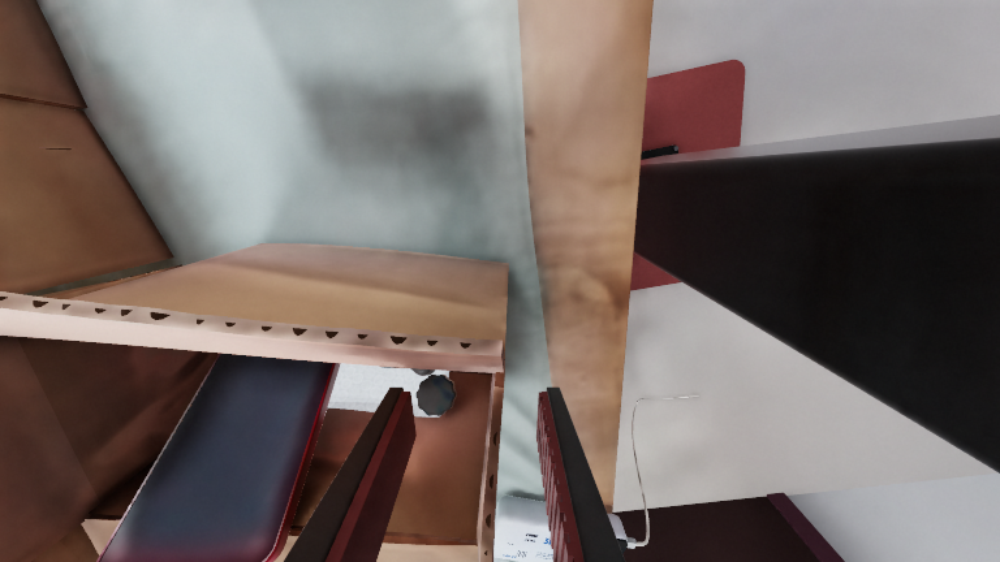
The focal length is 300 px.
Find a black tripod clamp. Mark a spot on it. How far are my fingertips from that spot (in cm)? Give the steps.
Where the fingertips would meet: at (475, 415), depth ≈ 10.8 cm
Black tripod clamp: at (439, 388), depth ≈ 22.1 cm
Ahead = object depth - fingertip depth = 22.1 - 10.8 = 11.3 cm
Right of the fingertips ≈ -3.6 cm
Down from the fingertips ≈ 3.2 cm
Straight-line distance = √(ahead² + right² + down²) = √(11.3² + (-3.6)² + 3.2²) = 12.3 cm
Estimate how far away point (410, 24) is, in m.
0.193
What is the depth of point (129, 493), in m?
0.160
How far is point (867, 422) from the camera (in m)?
0.948
